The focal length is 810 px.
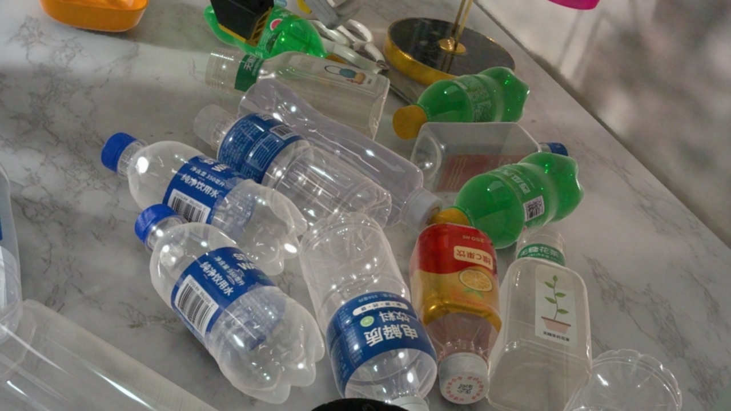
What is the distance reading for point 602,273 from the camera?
67.7 centimetres

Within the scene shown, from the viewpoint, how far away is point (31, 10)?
2.619 feet

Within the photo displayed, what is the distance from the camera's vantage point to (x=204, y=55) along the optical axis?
32.02 inches

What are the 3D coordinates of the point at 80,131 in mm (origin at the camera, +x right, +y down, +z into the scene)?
(-231, -60, 656)

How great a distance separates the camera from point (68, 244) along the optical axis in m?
0.55

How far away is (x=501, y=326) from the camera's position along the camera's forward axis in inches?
20.81

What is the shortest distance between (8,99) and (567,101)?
599 millimetres

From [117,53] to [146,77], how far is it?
48 mm

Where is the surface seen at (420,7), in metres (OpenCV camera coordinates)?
(0.073, -0.262, 1.071)

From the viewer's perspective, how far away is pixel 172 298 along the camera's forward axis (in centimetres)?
49.0

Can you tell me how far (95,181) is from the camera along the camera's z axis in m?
0.61

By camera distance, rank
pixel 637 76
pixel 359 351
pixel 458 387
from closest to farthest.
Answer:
1. pixel 359 351
2. pixel 458 387
3. pixel 637 76

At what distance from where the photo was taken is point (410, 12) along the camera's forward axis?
1.05 metres

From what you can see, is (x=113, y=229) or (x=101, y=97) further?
(x=101, y=97)

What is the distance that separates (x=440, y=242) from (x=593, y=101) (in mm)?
455

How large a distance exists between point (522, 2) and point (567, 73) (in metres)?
0.14

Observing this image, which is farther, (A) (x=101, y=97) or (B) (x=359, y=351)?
(A) (x=101, y=97)
